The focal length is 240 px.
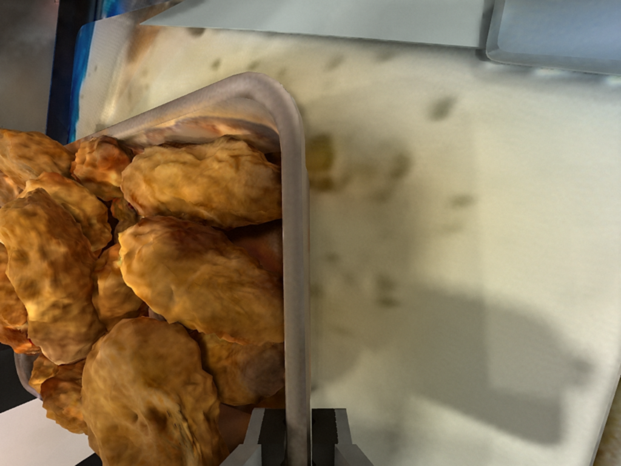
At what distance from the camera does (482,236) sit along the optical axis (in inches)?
4.28

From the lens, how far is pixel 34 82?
0.248 meters

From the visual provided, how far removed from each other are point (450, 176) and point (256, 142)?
10.4 cm

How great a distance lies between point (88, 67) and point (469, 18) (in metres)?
0.339

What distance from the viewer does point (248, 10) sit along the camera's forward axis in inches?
6.32

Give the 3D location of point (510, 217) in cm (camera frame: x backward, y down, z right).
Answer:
(-10.5, -0.7, 8.5)

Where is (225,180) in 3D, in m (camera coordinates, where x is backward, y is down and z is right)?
(-0.126, -0.027, -0.044)

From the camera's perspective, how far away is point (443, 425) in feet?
0.380

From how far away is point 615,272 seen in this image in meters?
0.091

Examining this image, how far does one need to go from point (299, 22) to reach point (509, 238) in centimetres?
16.1

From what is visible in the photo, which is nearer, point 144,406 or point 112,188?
point 144,406

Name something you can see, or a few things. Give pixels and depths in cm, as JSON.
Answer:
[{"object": "fried wing", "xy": [216, 296], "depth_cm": 10.7}]

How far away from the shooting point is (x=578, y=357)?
0.314 ft

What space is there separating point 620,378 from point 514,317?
0.048 metres

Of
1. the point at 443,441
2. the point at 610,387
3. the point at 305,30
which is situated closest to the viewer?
the point at 610,387

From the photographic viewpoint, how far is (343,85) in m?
0.136

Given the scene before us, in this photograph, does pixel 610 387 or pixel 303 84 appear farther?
pixel 303 84

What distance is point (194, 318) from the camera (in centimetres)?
10.7
